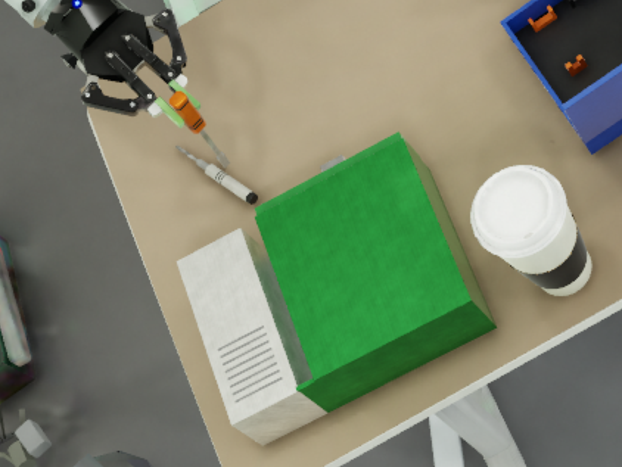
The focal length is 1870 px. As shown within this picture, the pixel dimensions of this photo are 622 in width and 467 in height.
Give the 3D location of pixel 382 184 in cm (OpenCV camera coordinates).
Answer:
(7.4, -5.0, 194.1)

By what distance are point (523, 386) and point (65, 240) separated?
91.1 centimetres

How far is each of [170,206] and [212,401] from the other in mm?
249

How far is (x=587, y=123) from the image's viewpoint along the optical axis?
1841 mm

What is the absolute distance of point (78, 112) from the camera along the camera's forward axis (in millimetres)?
3413

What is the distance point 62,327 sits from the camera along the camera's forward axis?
3249 mm

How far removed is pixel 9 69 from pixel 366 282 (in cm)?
176.2

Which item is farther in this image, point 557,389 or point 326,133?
point 557,389

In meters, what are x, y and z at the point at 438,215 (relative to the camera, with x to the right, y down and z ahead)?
(0.131, -0.018, 1.918)

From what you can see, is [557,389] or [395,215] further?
[557,389]

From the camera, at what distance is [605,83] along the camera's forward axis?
5.711 feet

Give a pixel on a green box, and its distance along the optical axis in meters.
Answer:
(295, 313), 1.925 meters

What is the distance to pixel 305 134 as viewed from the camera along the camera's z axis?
2105 mm

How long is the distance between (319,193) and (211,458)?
115.5 cm

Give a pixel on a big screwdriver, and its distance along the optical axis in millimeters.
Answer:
(195, 123), 1941 millimeters

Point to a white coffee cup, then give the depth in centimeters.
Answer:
(565,267), 183.1 centimeters

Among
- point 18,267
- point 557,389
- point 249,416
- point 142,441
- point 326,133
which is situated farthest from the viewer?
point 18,267

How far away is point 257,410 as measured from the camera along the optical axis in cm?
190.7

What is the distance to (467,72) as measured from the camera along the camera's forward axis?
2051mm

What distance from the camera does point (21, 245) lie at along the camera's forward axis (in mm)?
3352
